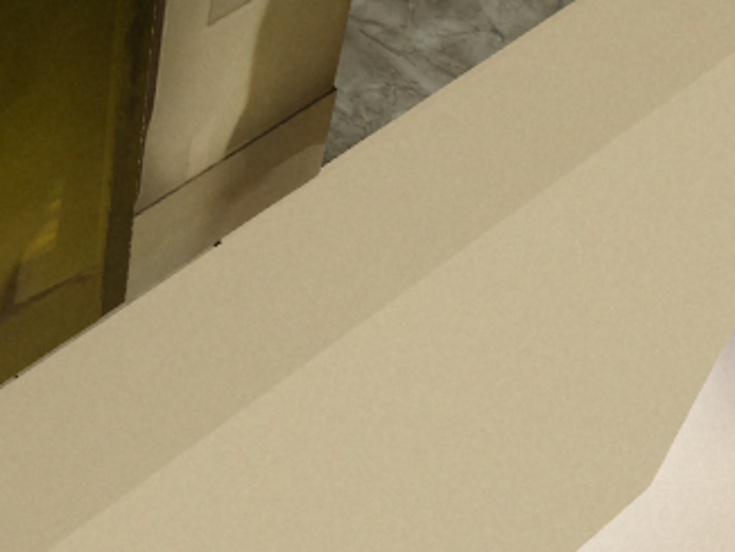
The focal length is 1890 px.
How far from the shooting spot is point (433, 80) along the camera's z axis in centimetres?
123.0

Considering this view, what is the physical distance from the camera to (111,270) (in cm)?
103.9

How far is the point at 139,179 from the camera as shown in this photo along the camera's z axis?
1003 mm

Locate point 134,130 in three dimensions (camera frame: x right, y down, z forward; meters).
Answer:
(-0.118, -0.074, 0.959)

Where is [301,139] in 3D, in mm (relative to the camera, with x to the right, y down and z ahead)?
(-39, -80, 1115)

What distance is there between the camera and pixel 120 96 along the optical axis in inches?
36.55

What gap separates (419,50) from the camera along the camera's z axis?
1.245 meters

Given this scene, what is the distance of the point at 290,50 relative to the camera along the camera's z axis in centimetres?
103.8

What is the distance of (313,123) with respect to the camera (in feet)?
3.650

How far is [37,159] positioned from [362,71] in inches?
14.22

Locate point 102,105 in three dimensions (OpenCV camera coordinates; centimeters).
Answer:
(-12.9, -8.3, 92.1)

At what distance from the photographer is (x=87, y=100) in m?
0.907

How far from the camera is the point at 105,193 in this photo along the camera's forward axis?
0.978m
